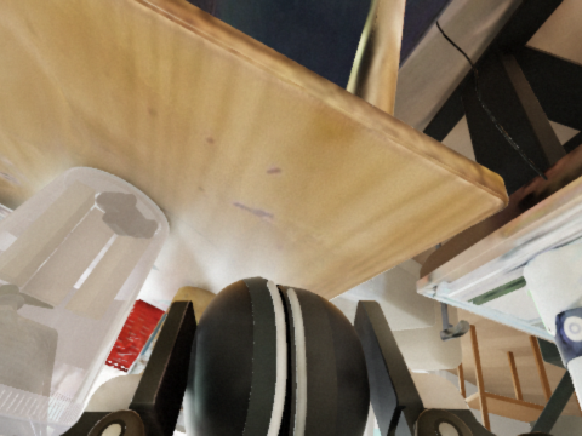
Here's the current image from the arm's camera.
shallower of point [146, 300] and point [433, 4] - Point [146, 300].
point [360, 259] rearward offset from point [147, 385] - 12.3 cm.
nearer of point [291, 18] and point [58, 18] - Point [58, 18].
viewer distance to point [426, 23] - 53.2 cm.
